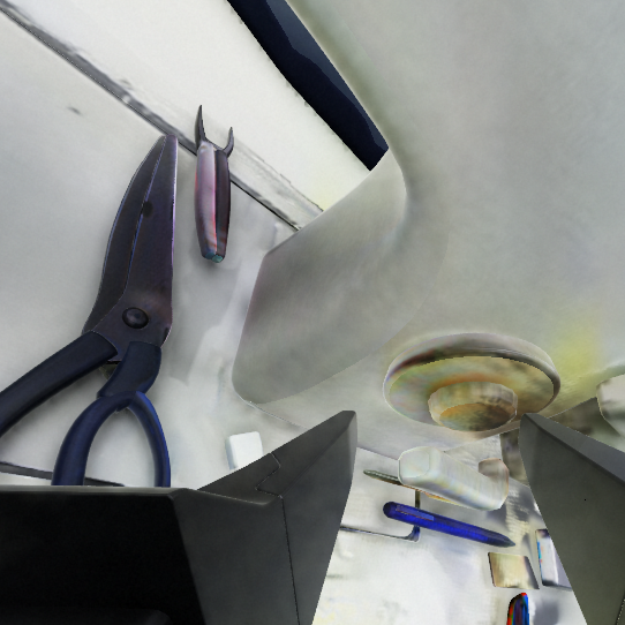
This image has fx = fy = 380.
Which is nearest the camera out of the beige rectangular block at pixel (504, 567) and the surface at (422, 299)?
surface at (422, 299)

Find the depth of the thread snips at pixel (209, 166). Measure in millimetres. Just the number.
242

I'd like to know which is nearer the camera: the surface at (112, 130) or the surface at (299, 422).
surface at (299, 422)

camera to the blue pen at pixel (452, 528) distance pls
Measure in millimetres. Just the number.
218

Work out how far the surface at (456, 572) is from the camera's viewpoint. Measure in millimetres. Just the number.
216

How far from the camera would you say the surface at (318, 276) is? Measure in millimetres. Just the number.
169

